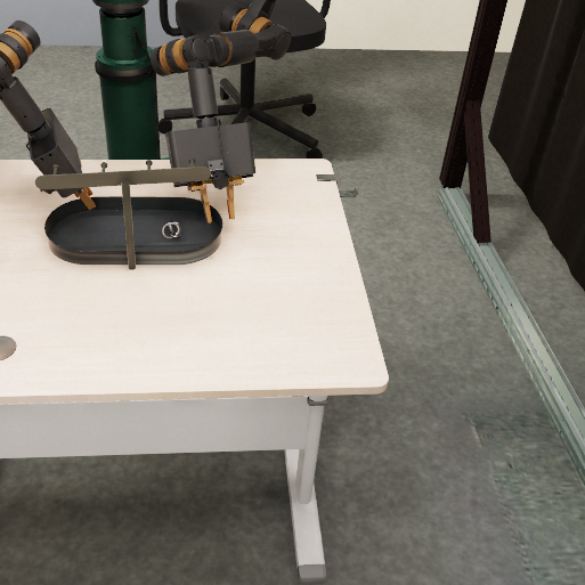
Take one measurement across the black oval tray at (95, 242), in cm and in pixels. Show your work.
Physical span ≈ 29.5 cm
Opposite edges: (46, 219), (217, 211)
Span in the image = sqrt((217 - 46)^2 + (219 - 211)^2) = 171 px
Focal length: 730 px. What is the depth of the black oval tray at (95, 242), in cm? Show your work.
Depth = focal length * physical span / span in the image = 730 * 29.5 / 171 = 125.9 cm
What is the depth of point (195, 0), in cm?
258.3
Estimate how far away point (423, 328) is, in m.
2.007
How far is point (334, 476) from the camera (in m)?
1.629
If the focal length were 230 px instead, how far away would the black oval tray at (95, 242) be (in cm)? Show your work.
Depth = focal length * physical span / span in the image = 230 * 29.5 / 171 = 39.7 cm
